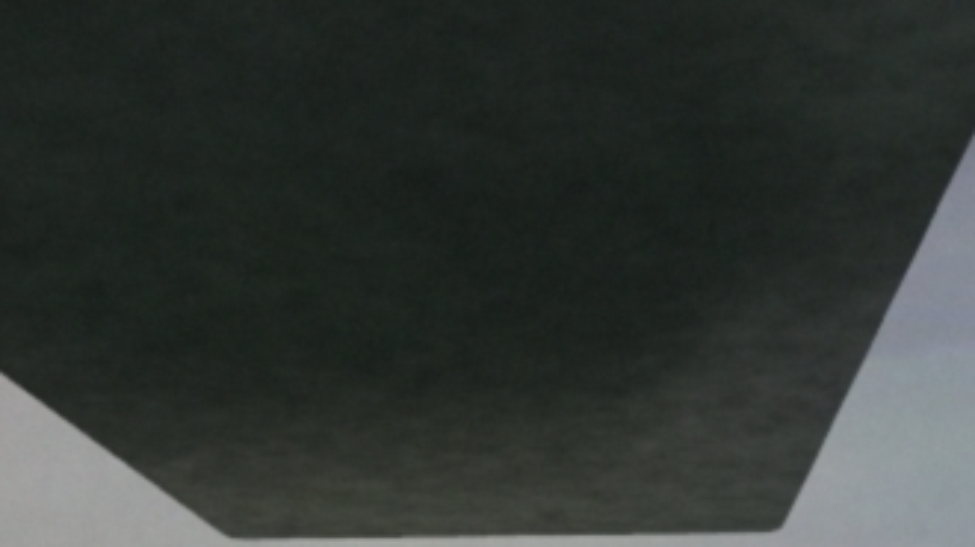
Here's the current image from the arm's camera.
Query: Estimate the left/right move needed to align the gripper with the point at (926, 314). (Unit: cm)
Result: right by 4.8 cm
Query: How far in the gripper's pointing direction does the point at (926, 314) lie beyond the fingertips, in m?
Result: about 0.034 m
